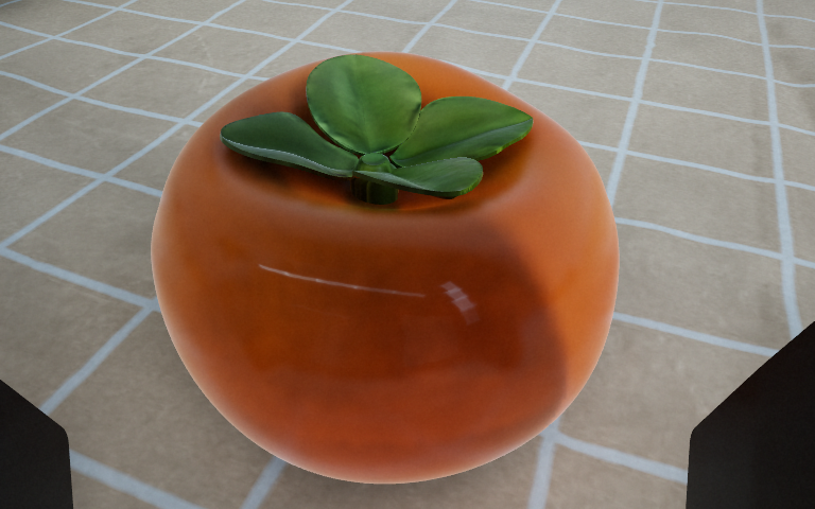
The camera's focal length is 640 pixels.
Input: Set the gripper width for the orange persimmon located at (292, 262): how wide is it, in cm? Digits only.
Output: 7
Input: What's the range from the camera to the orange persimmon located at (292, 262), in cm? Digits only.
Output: 8
